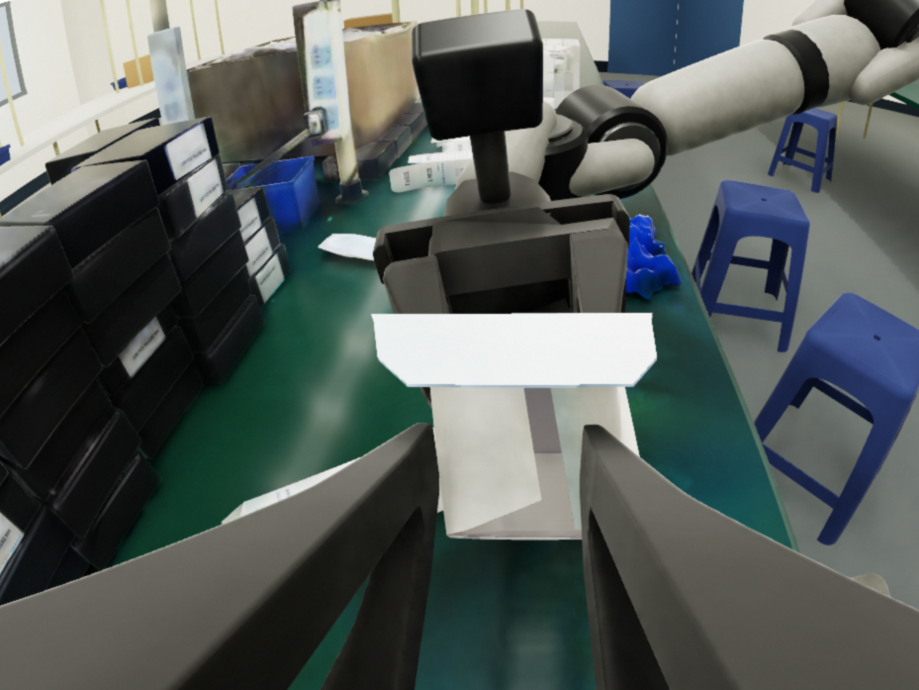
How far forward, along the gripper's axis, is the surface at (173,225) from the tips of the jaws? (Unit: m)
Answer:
0.26 m.
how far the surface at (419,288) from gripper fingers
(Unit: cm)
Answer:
9 cm.
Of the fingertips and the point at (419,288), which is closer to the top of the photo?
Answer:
The point at (419,288).
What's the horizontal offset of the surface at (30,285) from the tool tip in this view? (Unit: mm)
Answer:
275 mm left.
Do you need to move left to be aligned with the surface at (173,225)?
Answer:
Yes.
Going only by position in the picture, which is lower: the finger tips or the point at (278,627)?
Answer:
The point at (278,627).
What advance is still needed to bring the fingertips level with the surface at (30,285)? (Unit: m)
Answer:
0.11 m.
